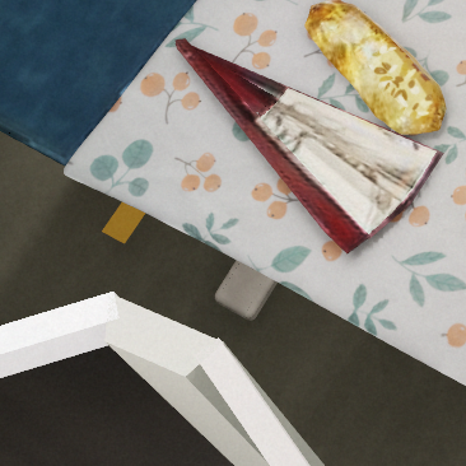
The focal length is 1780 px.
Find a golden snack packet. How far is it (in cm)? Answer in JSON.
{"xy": [408, 97], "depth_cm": 195.8}
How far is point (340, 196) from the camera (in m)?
1.934
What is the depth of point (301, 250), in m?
1.935
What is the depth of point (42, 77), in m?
2.054
